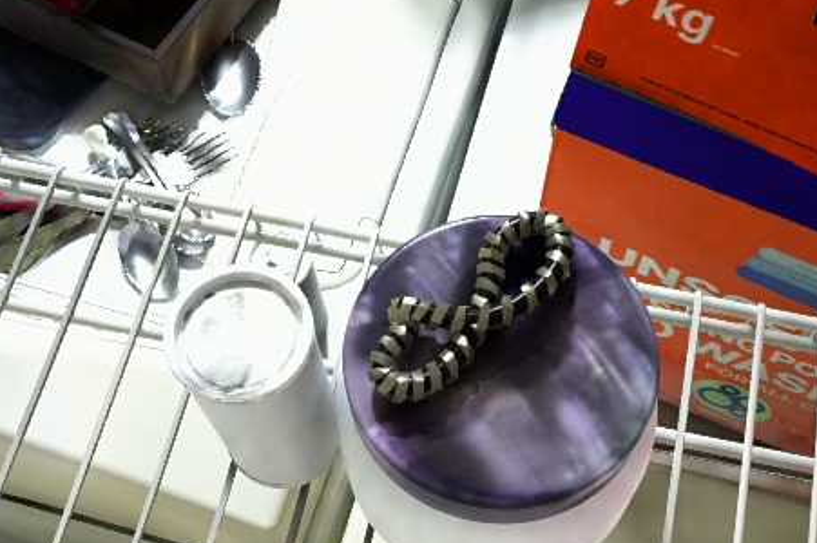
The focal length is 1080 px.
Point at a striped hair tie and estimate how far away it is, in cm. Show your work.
Location: (497, 314)
Endpoints: (369, 378), (572, 231)
Size in pixels = sqrt((572 - 369)**2 + (378 - 231)**2) = 251 px
Real size ~ 7.3 cm
Distance = focal length * real size / size in pixels = 1080 * 7.3 / 251 = 31.4 cm
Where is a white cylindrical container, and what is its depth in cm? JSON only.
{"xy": [279, 422], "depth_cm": 31.5}
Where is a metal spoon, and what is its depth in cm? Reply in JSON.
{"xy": [230, 73], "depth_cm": 81.0}
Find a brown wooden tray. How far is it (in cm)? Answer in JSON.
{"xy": [156, 2], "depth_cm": 81.9}
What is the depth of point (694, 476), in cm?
61.4
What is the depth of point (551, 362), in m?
0.303
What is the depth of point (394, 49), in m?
0.818
